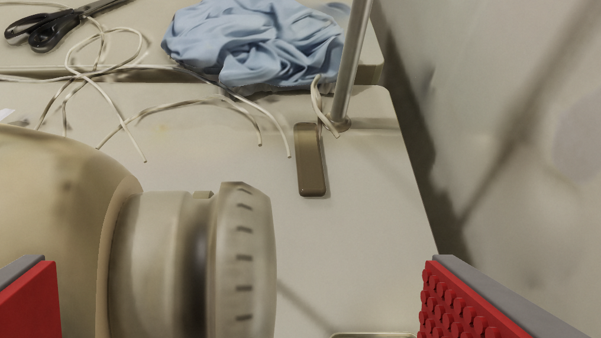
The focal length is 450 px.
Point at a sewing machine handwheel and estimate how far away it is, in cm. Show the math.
Position in the image: (226, 271)
Edges: (109, 279), (276, 279)
Size in the image = 276 - 109 = 167 px
True size: about 6.1 cm
Depth = focal length * true size / size in the image = 450 * 6.1 / 167 = 16.4 cm
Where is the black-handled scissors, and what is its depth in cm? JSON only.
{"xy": [47, 22], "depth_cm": 61.7}
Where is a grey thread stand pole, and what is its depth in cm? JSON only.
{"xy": [361, 3], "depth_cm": 38.4}
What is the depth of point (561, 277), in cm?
43.7
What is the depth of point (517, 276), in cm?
50.7
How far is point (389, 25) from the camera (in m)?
0.961
